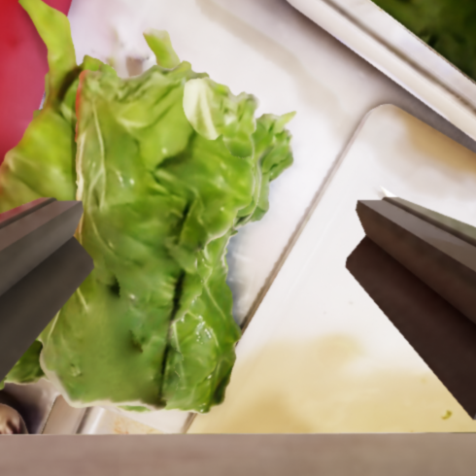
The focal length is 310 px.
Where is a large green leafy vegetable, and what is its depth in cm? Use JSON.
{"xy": [172, 215], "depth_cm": 17.8}
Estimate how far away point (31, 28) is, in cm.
19.0
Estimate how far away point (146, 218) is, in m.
0.177
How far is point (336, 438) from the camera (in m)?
0.022
